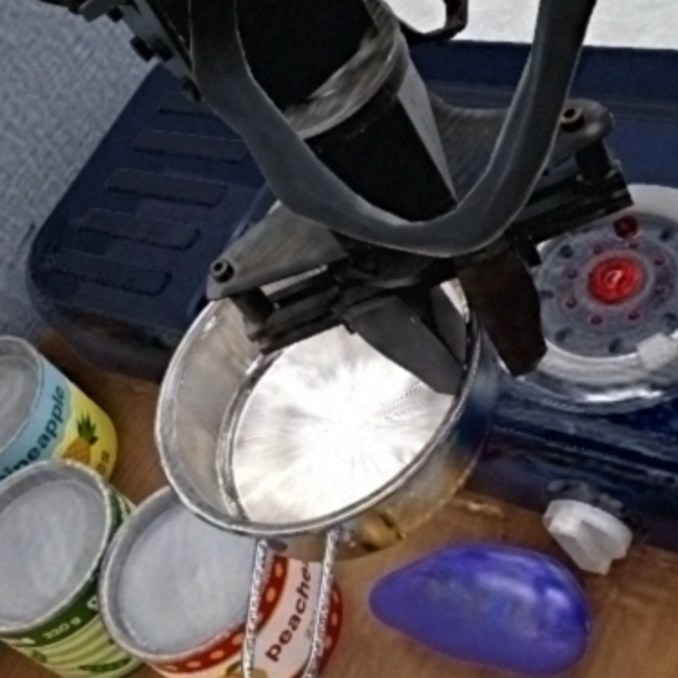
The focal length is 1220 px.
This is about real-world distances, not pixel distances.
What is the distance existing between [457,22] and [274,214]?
0.065 metres

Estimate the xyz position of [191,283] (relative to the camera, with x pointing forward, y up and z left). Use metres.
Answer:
(0.497, 0.023, 0.060)

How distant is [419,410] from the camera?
0.344 m

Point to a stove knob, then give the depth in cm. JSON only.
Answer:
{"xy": [590, 548], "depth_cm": 38.1}

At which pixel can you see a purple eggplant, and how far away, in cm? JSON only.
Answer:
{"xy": [517, 591], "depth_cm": 36.2}

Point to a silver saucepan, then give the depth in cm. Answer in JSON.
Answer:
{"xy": [345, 463], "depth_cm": 34.5}

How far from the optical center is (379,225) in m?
0.153

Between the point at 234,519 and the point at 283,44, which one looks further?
the point at 234,519

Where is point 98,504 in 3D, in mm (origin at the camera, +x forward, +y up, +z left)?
(441, -60, 88)

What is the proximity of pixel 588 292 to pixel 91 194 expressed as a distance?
0.256m

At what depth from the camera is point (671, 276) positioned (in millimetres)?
398

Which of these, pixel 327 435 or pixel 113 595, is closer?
pixel 327 435

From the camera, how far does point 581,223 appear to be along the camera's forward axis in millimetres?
293

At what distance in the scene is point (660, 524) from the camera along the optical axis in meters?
0.373

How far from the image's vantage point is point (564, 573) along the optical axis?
1.219 ft

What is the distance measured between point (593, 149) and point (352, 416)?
11.3 centimetres

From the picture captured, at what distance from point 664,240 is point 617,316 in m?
0.033

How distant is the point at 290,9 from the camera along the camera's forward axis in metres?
0.234

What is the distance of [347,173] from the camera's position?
264 millimetres
